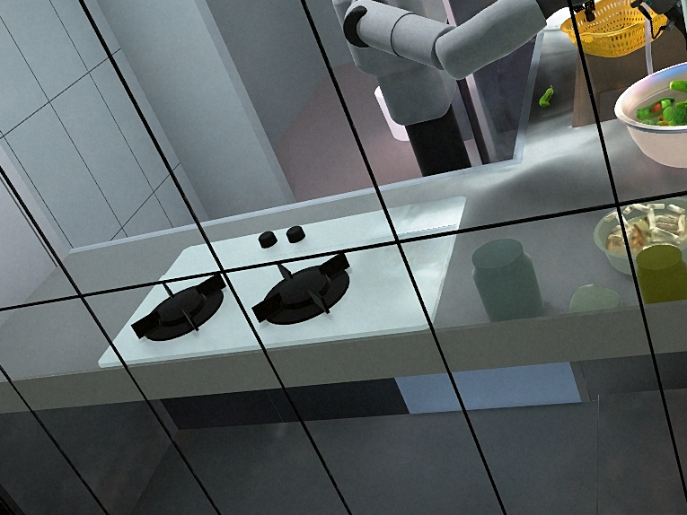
The estimated depth of the dark green jar seen at (515, 271) from the camera is 1.17m.
In the real scene, the dark green jar seen at (515, 271) and the spot at (87, 475) are separated by 1.45m, point to point.
The straight-line distance between the spot at (280, 266) and the spot at (17, 247) is 0.88m.
Measured point to point, the spot at (412, 403) and the spot at (260, 441) are 0.47m apart.
Checking the spot at (260, 441) against the spot at (405, 50), the farther from the camera turns out to be the spot at (260, 441).
